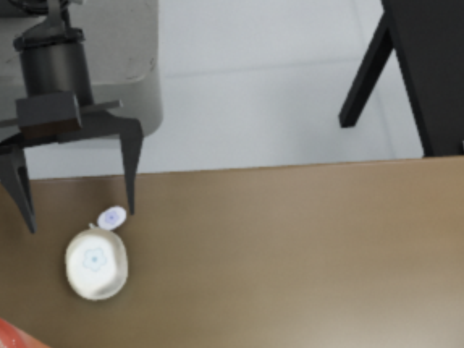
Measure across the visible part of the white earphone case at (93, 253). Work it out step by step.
Real span ≈ 5.5 cm
Endpoints: (66, 253), (125, 253)
Span in the image = 125 − 66 = 59 px
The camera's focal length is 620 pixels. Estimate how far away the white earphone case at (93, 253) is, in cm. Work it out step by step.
Depth = focal length × real span ÷ span in the image = 620 × 5.5 ÷ 59 = 57.8 cm
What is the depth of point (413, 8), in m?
0.81
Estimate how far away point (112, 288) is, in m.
0.56
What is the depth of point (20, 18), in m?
0.98
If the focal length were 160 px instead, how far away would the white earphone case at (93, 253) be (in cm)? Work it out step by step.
Depth = focal length × real span ÷ span in the image = 160 × 5.5 ÷ 59 = 14.9 cm
